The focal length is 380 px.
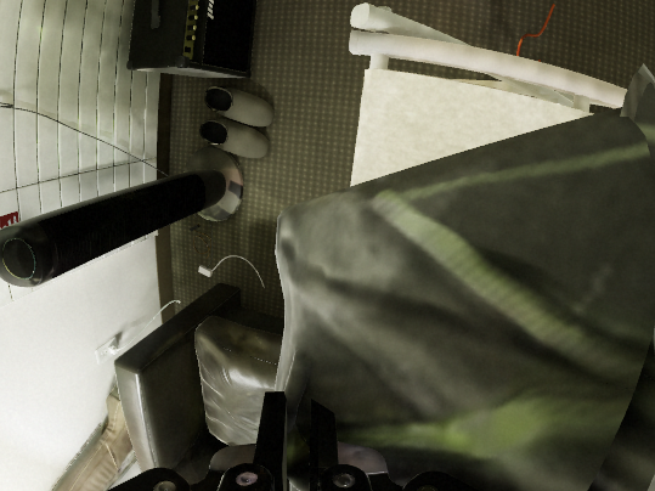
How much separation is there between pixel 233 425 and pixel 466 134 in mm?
1292

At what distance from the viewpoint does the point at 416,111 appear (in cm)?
18.6

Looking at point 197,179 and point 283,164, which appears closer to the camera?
point 197,179

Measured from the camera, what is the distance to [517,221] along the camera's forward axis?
0.075 m

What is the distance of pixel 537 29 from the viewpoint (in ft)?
3.003

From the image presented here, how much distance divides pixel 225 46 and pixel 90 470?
1.610 m

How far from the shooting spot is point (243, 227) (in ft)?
4.657

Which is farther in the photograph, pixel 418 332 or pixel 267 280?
pixel 267 280

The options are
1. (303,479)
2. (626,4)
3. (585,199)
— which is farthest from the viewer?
(626,4)

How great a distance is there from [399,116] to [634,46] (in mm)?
1300

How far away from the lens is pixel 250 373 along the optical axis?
3.467ft

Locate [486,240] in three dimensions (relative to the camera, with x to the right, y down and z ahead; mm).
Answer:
(35, -1, 78)

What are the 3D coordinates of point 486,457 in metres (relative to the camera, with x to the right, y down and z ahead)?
(0.033, 0.043, 0.063)

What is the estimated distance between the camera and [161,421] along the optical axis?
3.490 ft

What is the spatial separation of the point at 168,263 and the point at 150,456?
834 millimetres

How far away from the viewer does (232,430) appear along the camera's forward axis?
1218 millimetres

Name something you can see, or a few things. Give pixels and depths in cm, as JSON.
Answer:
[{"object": "folding stand", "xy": [412, 40], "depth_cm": 17.3}, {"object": "tower fan", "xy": [74, 230], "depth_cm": 68.1}, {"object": "slipper", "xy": [240, 111], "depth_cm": 120.4}, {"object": "amplifier", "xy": [201, 34], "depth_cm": 89.7}]

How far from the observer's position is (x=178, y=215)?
1.071m
